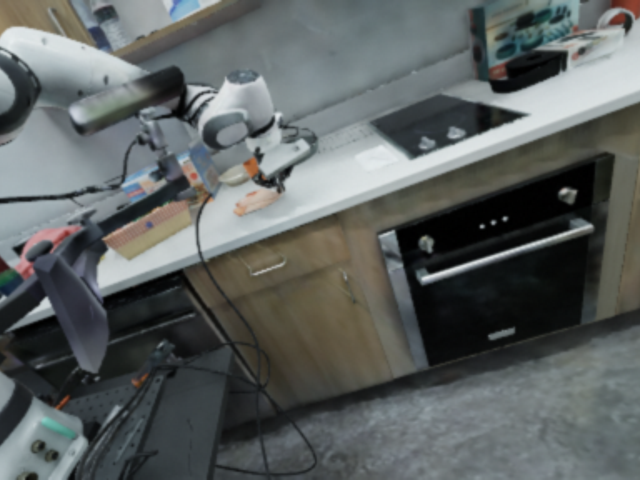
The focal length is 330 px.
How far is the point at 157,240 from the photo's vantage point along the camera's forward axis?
994 millimetres

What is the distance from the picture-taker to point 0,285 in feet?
3.074

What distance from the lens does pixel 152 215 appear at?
0.948 meters

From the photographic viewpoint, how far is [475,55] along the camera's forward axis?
4.046 feet

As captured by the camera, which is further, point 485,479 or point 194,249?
point 485,479

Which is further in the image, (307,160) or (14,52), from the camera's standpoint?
(307,160)

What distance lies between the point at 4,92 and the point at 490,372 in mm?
1520

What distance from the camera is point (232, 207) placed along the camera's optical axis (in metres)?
1.048

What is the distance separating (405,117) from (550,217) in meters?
0.546

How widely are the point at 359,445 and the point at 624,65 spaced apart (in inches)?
54.36

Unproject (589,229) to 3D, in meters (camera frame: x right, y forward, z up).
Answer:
(0.682, 0.917, 0.028)

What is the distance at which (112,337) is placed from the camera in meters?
0.957

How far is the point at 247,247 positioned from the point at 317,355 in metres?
0.489

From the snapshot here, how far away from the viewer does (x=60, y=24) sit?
2.616 ft

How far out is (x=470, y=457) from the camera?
1083 mm

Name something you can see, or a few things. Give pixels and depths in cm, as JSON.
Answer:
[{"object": "wooden drawer", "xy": [269, 270], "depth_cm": 89.0}, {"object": "peach napkin", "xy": [257, 204], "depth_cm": 98.5}, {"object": "oven door", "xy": [495, 312], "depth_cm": 109.7}]

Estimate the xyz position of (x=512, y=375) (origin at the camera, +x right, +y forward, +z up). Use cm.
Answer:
(67.9, 125.5, -48.6)

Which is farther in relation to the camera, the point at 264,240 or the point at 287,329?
the point at 287,329
